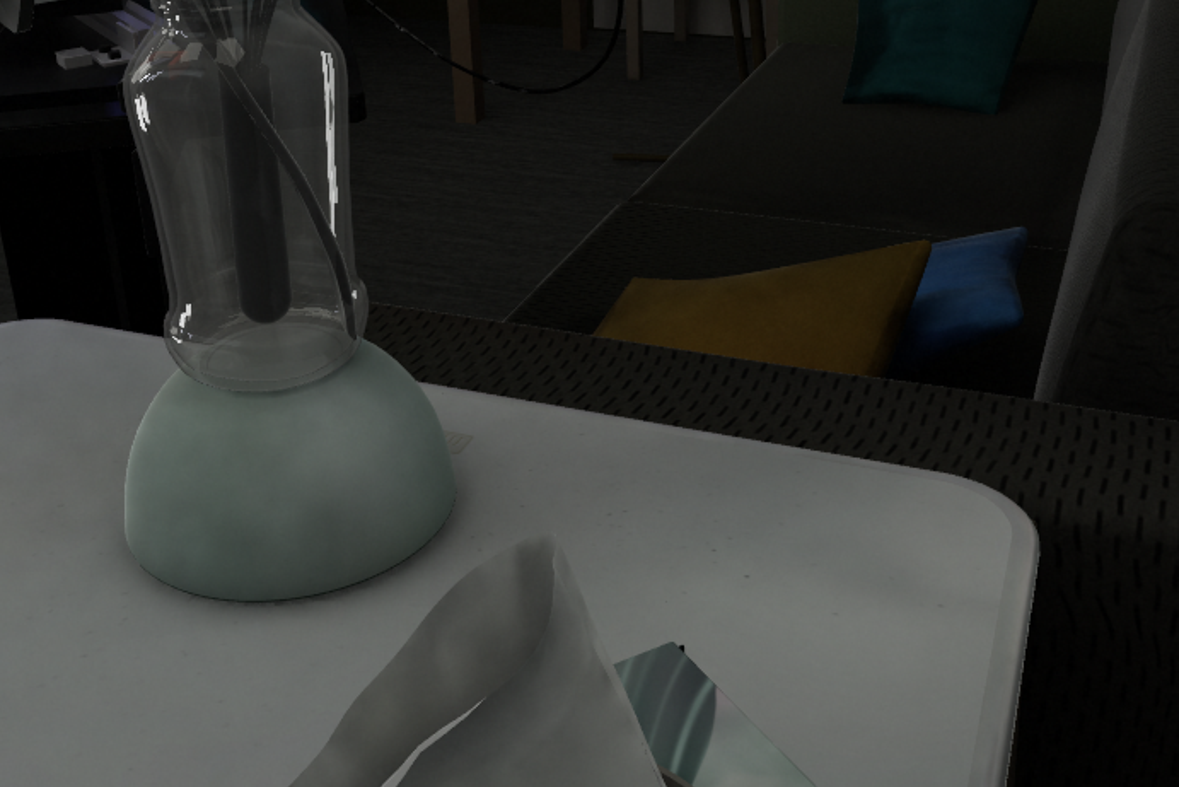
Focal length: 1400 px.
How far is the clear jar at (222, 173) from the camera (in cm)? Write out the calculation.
Actual size ≈ 8.2 cm
Edge pixels: (146, 183), (349, 158)
Size in pixels = √((349 − 146)² + (183 − 158)²) = 205 px
Depth = focal length × actual size / size in pixels = 1400 × 8.2 / 205 = 56.0 cm
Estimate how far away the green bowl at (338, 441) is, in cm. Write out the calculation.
Actual size ≈ 14.0 cm
Edge pixels: (124, 503), (448, 449)
Size in pixels = √((448 − 124)² + (503 − 449)²) = 328 px
Depth = focal length × actual size / size in pixels = 1400 × 14.0 / 328 = 59.8 cm
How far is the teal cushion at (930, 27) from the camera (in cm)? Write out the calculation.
Actual size ≈ 22.4 cm
Edge pixels: (856, 22), (1025, 34)
Size in pixels = √((1025 − 856)² + (34 − 22)²) = 169 px
Depth = focal length × actual size / size in pixels = 1400 × 22.4 / 169 = 185.6 cm
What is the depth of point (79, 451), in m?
0.689
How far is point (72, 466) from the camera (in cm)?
67.6
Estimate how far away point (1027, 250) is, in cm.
140.7
